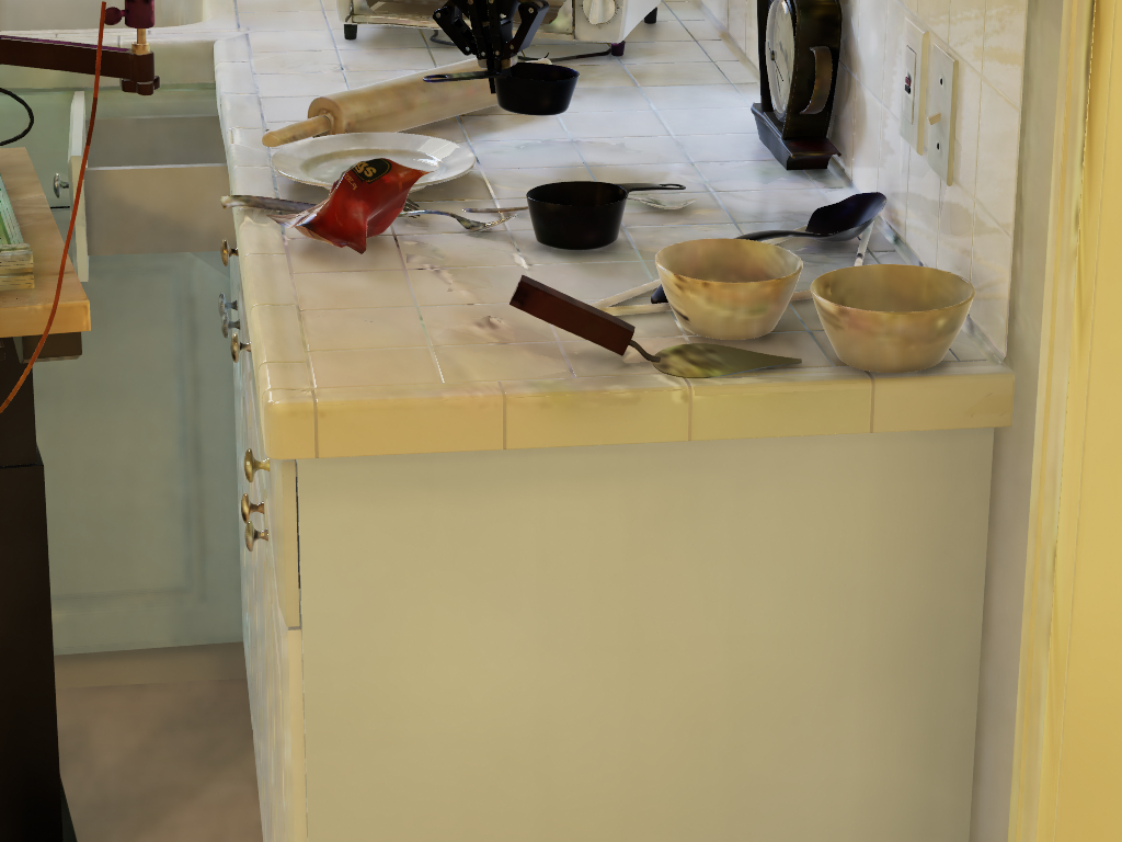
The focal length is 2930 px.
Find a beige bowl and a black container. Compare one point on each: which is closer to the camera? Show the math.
Beige bowl: at (885, 298), depth ≈ 256.7 cm
Black container: at (551, 84), depth ≈ 306.7 cm
Comparison: 256.7 < 306.7
Answer: beige bowl
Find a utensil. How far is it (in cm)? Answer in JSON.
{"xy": [614, 331], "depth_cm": 248.7}
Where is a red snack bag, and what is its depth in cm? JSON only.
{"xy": [358, 214], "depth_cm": 276.9}
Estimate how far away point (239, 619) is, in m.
3.905
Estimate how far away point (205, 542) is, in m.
3.858
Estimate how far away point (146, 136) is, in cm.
361.1
